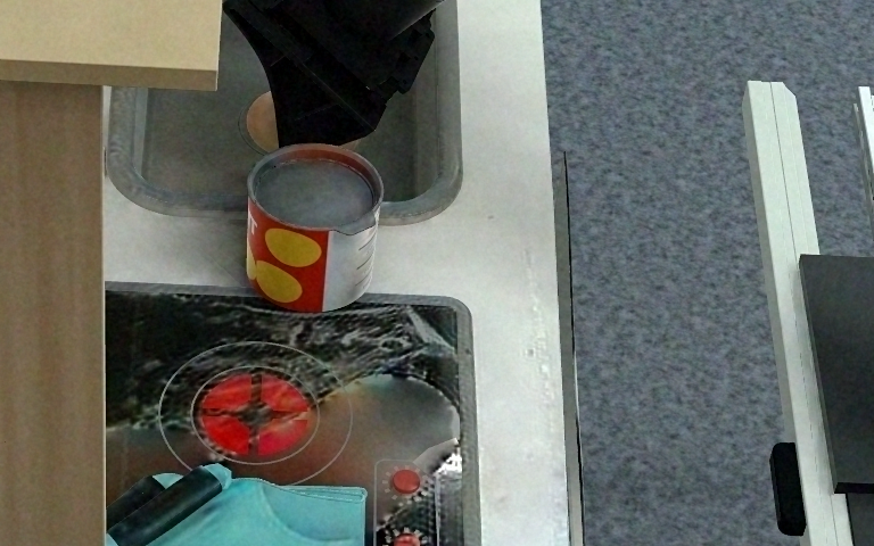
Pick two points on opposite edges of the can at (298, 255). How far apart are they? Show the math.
Physical size ≈ 6.2 cm
Endpoints: (247, 251), (373, 261)
Size in pixels = sqrt((373 - 247)^2 + (261 - 251)^2) = 126 px
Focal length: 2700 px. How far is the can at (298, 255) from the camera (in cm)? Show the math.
Depth = focal length * physical size / size in pixels = 2700 * 6.2 / 126 = 132.9 cm
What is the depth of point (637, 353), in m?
2.193
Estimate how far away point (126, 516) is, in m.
1.185
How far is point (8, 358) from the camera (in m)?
0.922
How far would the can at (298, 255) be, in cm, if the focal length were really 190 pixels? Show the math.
Depth = focal length * physical size / size in pixels = 190 * 6.2 / 126 = 9.3 cm
